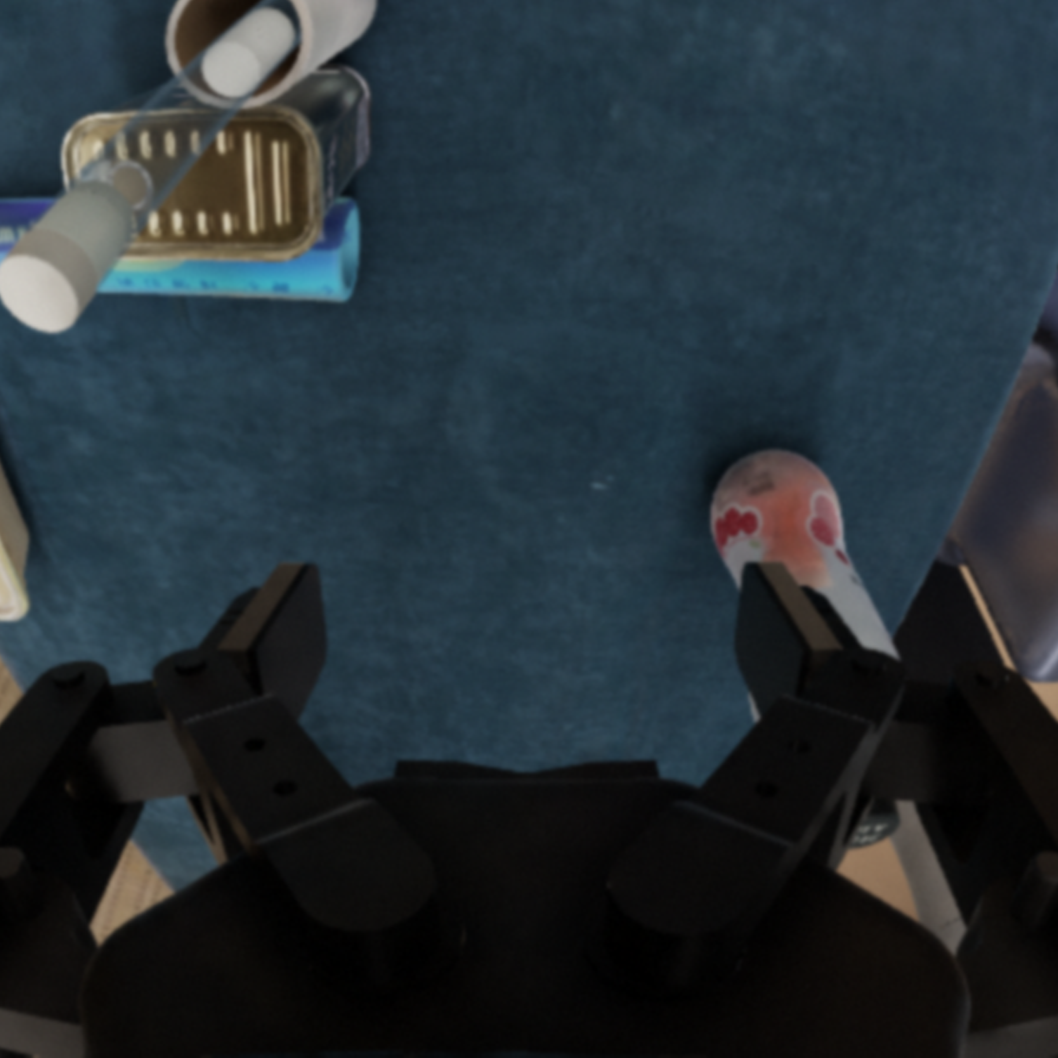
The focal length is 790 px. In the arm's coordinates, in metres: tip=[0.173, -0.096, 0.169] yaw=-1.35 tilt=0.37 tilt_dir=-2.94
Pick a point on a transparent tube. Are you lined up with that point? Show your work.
Transparent tube: at (119, 209)
Spot straight below the gripper: (534, 211)
Gap right in the picture ≈ -0.085 m
Gap up in the picture ≈ 0.072 m
Picture right, in the arm's axes = (cos(yaw), sin(yaw)) = (cos(-1.35), sin(-1.35)) = (0.219, -0.976)
Picture up, in the arm's axes = (-sin(yaw), cos(yaw)) = (0.976, 0.219)
Move = gap right × picture right + gap up × picture up = -0.085 × (0.219, -0.976) + 0.072 × (0.976, 0.219) = (0.052, 0.099) m
Target = tip + move = (0.173, -0.096) + (0.052, 0.099) = (0.225, 0.003) m
Length of the move = √(0.052² + 0.099²) = 0.112 m
Lined up (within 0.02 m)? 0.112 ≥ 0.02, so no
